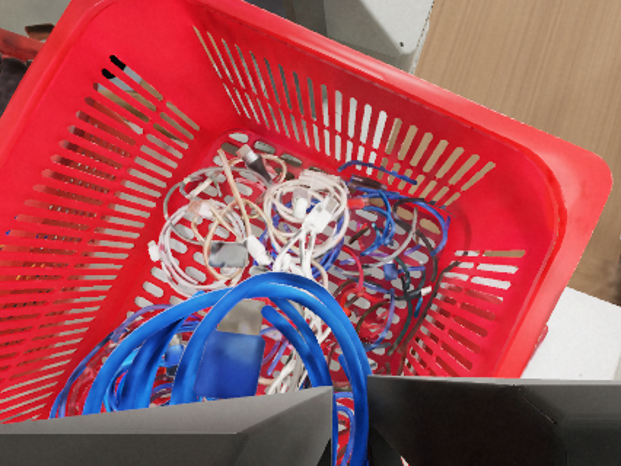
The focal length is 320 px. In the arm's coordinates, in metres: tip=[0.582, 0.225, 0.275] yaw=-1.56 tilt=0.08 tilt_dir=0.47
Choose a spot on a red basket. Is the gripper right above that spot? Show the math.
Red basket: pixel (22, 149)
Where the gripper would land: (352, 310)
Error right in the image ≈ -0.170 m
Error up in the image ≈ 0.098 m
Image right, in the arm's axes = (cos(yaw), sin(yaw)) = (cos(-1.56), sin(-1.56)) = (0.011, -1.000)
Image up, in the arm's axes = (-sin(yaw), cos(yaw)) = (1.000, 0.011)
Move = error right × image right + error up × image up = -0.170 × (0.011, -1.000) + 0.098 × (1.000, 0.011) = (0.096, 0.171) m
New position = tip + move = (0.582, 0.225) + (0.096, 0.171) = (0.678, 0.396) m
Length of the move = √(0.096² + 0.171²) = 0.196 m
Lined up (within 0.02 m)? 0.196 ≥ 0.02, so no
